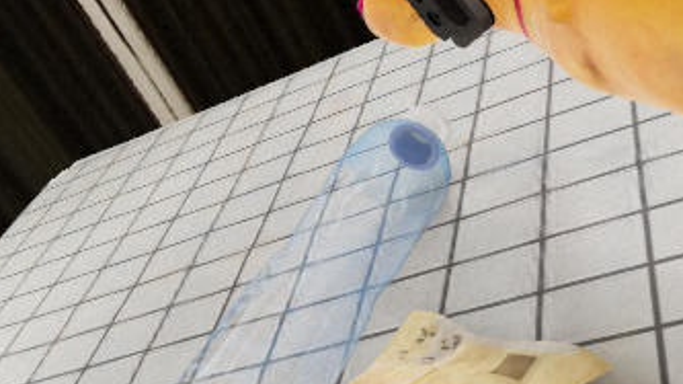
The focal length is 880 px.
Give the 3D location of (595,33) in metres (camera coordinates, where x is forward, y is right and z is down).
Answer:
(0.224, 0.064, -0.040)

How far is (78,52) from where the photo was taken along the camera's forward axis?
3.855 feet

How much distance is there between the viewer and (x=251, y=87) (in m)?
1.213

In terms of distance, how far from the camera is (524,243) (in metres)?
0.408

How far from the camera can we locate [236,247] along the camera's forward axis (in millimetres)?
553

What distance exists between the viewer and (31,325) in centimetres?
60.8

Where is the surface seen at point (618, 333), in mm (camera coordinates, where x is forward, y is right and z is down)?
(329, 106, 54)

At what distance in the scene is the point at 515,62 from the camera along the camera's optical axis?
1.895ft

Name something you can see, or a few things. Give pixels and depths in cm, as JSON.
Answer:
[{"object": "clear blue plastic bottle", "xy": [384, 200], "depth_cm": 41.1}]

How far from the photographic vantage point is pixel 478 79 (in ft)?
1.918

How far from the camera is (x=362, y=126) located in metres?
0.614

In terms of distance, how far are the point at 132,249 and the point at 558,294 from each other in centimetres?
36.0
